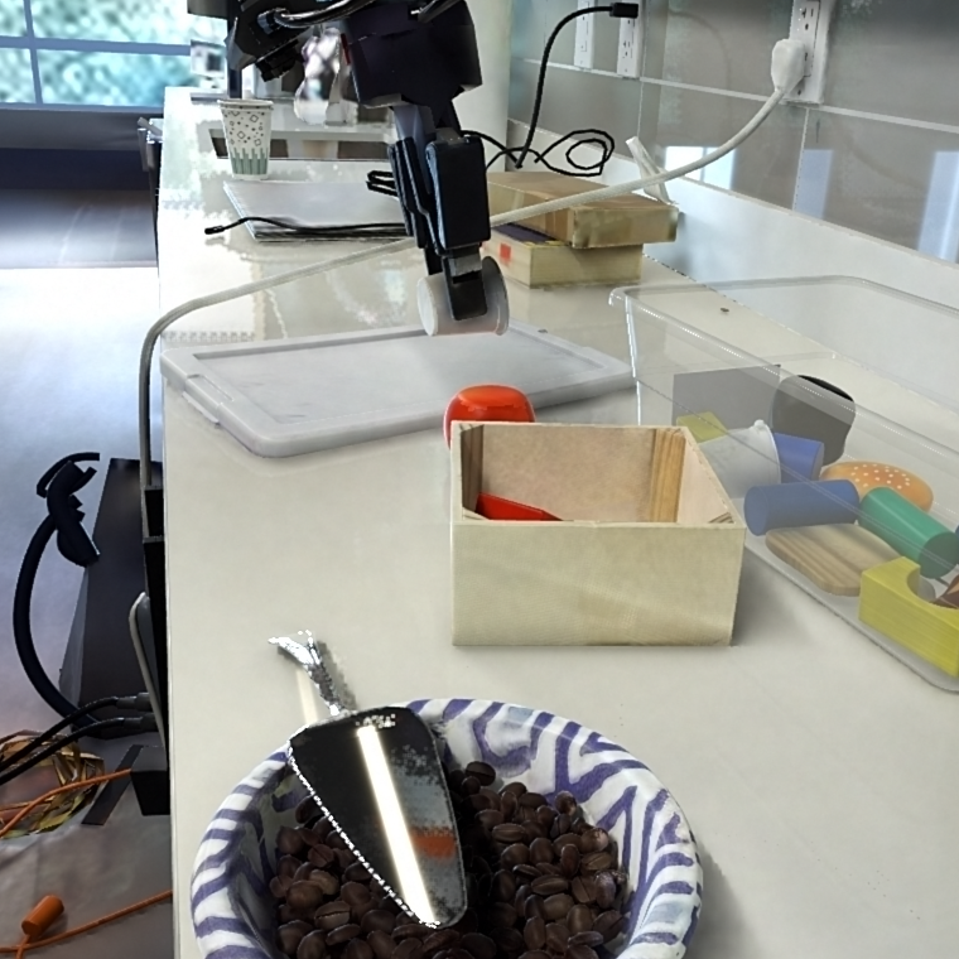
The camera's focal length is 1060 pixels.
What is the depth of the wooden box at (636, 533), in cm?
47.4
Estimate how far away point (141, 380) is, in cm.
92.7
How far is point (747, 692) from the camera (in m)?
0.468
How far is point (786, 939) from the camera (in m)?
0.340
